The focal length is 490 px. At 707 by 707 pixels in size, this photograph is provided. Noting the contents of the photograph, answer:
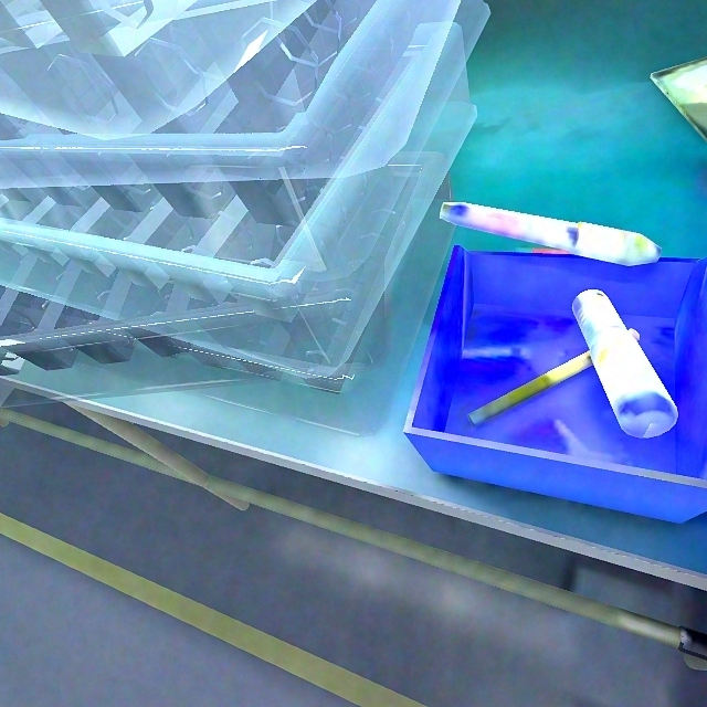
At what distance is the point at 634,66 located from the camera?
0.394 meters

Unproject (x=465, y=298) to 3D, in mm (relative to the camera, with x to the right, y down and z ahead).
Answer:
(66, -32, 285)

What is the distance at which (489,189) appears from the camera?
36.3 centimetres

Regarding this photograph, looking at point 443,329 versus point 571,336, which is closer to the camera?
point 443,329

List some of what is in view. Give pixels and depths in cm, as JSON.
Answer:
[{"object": "slender white cylinder", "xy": [502, 224], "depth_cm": 26.7}]

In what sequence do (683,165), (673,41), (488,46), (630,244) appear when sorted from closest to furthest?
(630,244) < (683,165) < (673,41) < (488,46)

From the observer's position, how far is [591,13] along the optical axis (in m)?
0.452

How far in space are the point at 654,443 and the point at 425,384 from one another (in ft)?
0.380

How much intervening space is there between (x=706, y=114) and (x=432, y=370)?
292mm

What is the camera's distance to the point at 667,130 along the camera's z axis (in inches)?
13.65

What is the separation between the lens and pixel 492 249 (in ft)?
1.087

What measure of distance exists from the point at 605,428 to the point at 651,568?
0.065m

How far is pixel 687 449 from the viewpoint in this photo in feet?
0.706

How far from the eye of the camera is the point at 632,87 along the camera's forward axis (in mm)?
381

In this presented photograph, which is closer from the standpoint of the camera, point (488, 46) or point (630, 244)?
point (630, 244)

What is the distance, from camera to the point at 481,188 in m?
0.366

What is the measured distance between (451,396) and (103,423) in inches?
24.49

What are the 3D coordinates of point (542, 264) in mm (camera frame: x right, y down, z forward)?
(110, -52, 282)
